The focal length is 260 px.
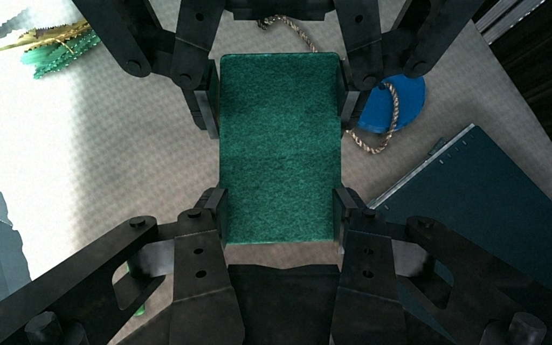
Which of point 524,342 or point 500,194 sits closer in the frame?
point 524,342

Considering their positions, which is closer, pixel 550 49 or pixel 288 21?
pixel 288 21

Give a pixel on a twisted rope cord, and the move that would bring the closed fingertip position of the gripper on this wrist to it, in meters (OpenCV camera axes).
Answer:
[294, 27], offset (0.021, -0.195, 0.183)

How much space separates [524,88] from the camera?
0.533m

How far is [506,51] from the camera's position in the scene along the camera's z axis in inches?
21.43

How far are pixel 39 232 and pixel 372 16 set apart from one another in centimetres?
37.5

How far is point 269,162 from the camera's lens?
0.405 feet

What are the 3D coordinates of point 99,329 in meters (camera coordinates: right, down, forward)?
(-0.049, 0.043, 0.070)

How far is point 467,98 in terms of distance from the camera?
312 mm

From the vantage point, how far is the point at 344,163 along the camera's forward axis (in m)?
0.299

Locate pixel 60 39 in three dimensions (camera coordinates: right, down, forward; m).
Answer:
(-0.254, -0.157, 0.302)

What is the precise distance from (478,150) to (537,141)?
0.285ft

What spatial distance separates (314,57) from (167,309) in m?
0.124

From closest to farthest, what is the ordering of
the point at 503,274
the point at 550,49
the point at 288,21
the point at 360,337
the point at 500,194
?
the point at 360,337 → the point at 503,274 → the point at 500,194 → the point at 288,21 → the point at 550,49

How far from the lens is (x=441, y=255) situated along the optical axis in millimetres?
77

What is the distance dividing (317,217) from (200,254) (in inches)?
2.60

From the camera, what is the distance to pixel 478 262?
70 mm

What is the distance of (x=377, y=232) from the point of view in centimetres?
8.5

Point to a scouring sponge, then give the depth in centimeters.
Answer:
(263, 182), 12.2 centimeters
